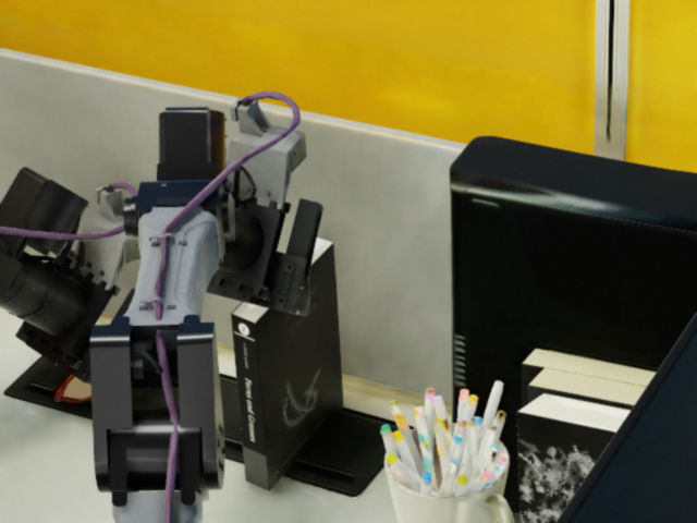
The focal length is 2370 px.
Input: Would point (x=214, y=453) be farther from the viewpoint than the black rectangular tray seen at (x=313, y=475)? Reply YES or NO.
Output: NO
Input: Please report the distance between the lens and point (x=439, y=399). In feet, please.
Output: 6.8 feet
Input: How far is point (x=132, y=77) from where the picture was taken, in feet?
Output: 7.5 feet
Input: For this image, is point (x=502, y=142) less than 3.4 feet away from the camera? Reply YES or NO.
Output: NO
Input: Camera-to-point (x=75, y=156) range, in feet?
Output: 7.7 feet
